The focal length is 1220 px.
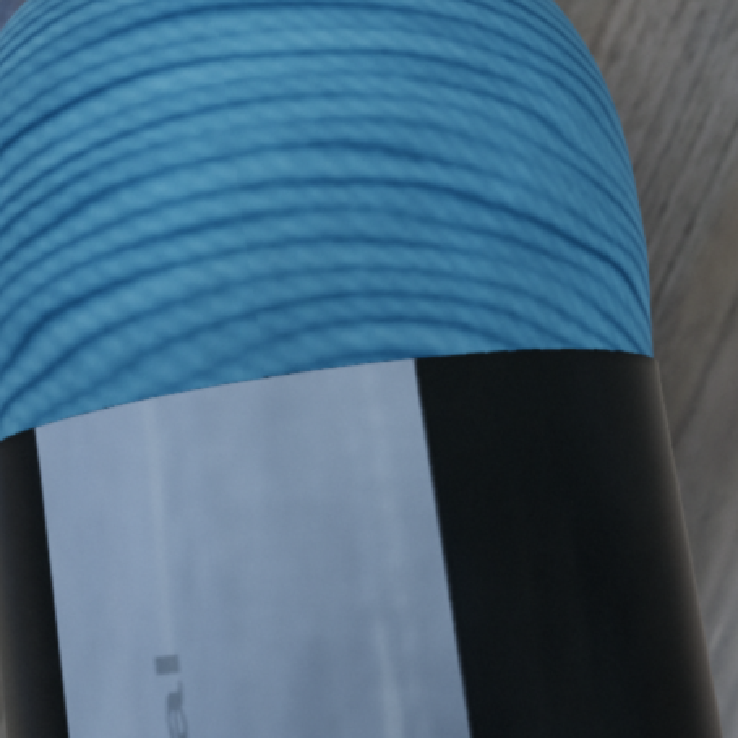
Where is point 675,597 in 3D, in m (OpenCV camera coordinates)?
(0.041, 0.031, 0.163)

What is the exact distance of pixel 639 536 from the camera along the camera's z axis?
0.520ft

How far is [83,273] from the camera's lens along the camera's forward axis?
5.94 inches

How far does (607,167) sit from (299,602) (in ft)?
0.24

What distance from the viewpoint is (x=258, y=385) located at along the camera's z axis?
0.474ft

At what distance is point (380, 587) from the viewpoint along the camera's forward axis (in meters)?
0.14

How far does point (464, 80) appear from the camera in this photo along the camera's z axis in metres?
0.15

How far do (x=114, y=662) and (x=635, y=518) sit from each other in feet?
0.22

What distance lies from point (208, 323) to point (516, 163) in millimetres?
44

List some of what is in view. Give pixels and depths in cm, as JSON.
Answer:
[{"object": "teal yarn", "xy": [466, 657], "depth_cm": 14.1}]

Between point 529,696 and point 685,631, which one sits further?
point 685,631

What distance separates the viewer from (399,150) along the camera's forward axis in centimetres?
14.8

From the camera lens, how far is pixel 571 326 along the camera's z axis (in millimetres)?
157

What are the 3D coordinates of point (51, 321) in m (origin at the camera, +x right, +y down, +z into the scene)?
(-0.039, -0.006, 0.154)

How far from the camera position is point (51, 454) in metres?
0.15

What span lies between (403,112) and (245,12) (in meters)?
0.02
